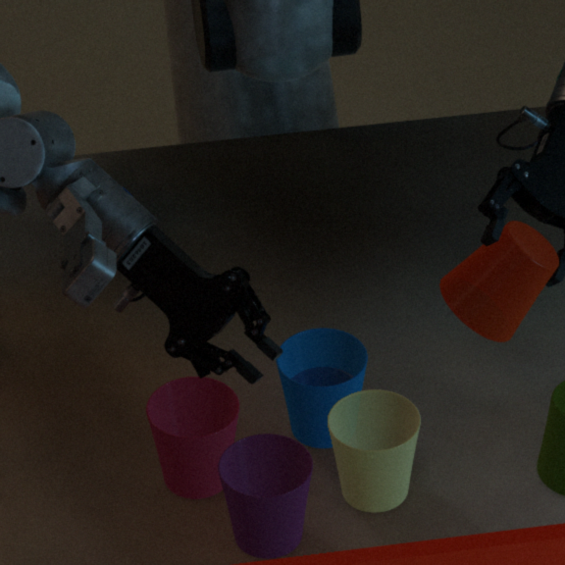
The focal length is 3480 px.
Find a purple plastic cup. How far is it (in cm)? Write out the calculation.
Position in the image: (281, 480)
Edges: (257, 434), (287, 553)
Span in pixels = sqrt((287 - 257)^2 + (553 - 434)^2) = 123 px
Actual span: about 10.2 cm
Distance = focal length * actual span / span in pixels = 3480 * 10.2 / 123 = 288.6 cm
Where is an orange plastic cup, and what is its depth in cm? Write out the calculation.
Position in the image: (526, 255)
Edges: (463, 322), (546, 238)
Span in pixels = sqrt((546 - 463)^2 + (322 - 238)^2) = 118 px
Actual span: about 10.2 cm
Distance = focal length * actual span / span in pixels = 3480 * 10.2 / 118 = 300.8 cm
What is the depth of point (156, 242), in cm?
285.1
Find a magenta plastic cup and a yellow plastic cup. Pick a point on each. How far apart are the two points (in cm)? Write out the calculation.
Magenta plastic cup: pixel (192, 413), depth: about 296.1 cm
Yellow plastic cup: pixel (360, 432), depth: about 295.0 cm
Offset in the image plane: about 14.4 cm
Depth offset = 296.1 - 295.0 = 1.1 cm
Straight-line distance = sqrt(offset in the image plane^2 + depth offset^2) = sqrt(14.4^2 + 1.1^2) = 14.4 cm
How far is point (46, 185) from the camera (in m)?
2.846
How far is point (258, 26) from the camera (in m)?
3.304
